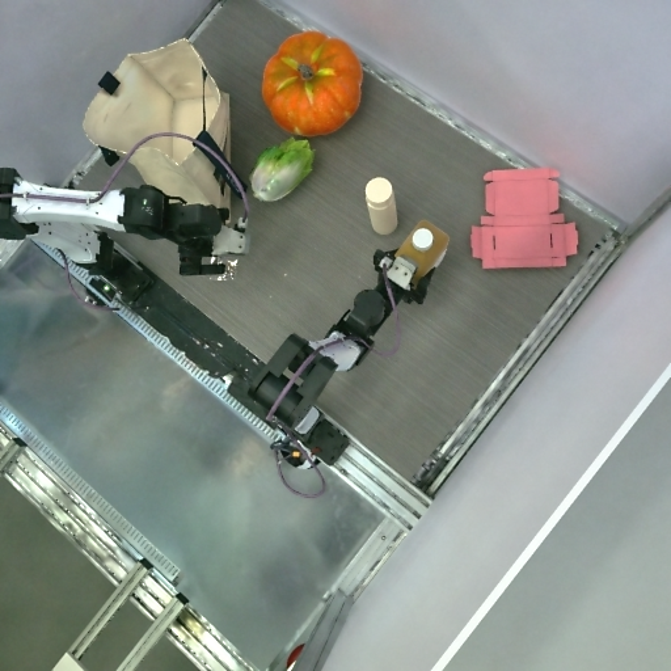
[request] camera to the pink unfolded box at x=524, y=191 distance pls
(in centimeters) Digits only.
[reply] 134
[request] Find the distance between the orange pumpkin at x=328, y=97 and the camera. (in centimeters) Digits only.
[reply] 132
[request] Is pixel x=302, y=340 at a shallower depth than pixel x=199, y=627? Yes or no?
[reply] Yes.
[request] Any idea how far the pink unfolded box at x=524, y=191 is from the green leafy vegetable at x=279, y=164? (in centimeters) Digits only.
[reply] 56
[request] Looking at this photo, what's the depth of the green leafy vegetable at x=279, y=164? (in centimeters) Digits only.
[reply] 134
[request] In this photo, does pixel x=172, y=278 lie less than 79 centimetres from the point the shot was taken from? Yes or no?
[reply] No.
[request] depth from camera for the cream bottle at x=379, y=218
(in centimeters) Digits only.
[reply] 127
[request] Distance of pixel x=499, y=311 from camera < 100 centimetres? Yes or no?
[reply] No.
